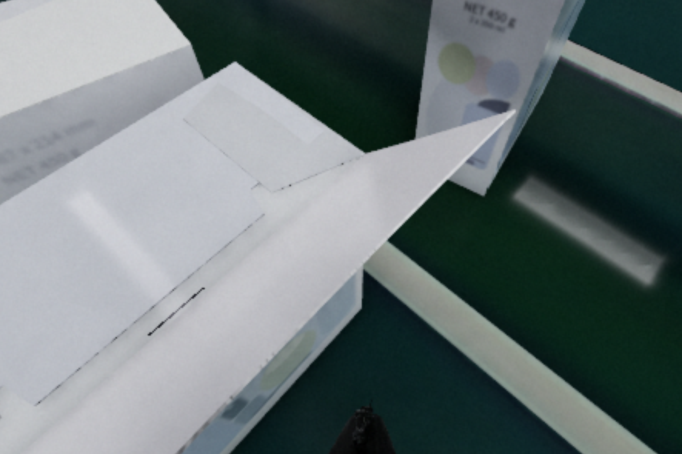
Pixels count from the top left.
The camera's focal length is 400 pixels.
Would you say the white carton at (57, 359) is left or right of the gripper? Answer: Left
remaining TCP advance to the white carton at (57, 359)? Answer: Approximately 0.028m
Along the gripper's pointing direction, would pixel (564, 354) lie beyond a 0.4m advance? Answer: No
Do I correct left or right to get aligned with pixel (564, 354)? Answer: Right
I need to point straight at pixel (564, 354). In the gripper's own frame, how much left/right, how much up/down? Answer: Right 0.156m, down 0.140m
